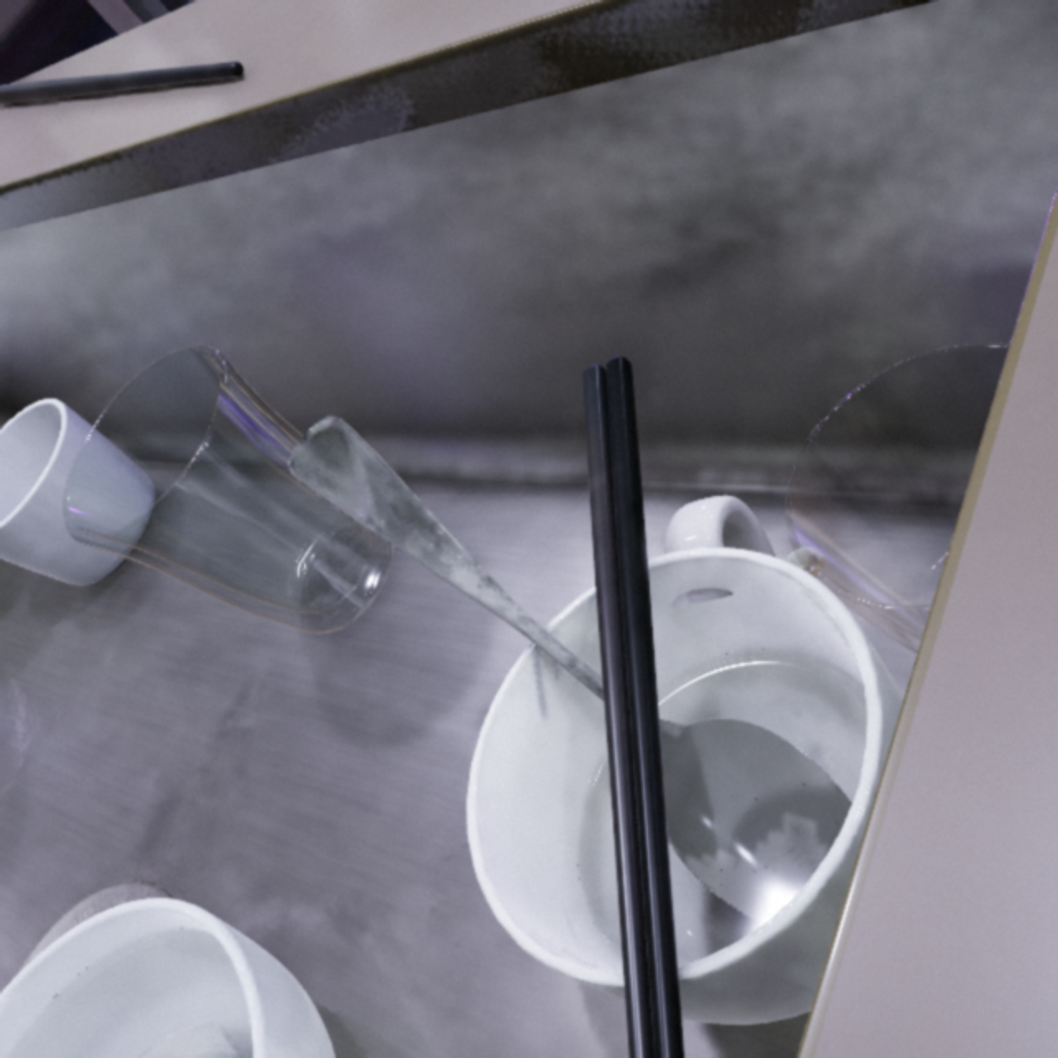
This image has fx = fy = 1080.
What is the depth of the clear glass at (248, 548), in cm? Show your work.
Physical size: about 12.9 cm
Edges: (107, 406), (331, 631)
Size in the image = sqrt((331 - 107)^2 + (631 - 406)^2) = 317 px
Depth = focal length * physical size / size in the image = 1080 * 12.9 / 317 = 43.9 cm
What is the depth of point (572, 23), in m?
0.249
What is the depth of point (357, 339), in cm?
43.8
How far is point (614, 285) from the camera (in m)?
0.338
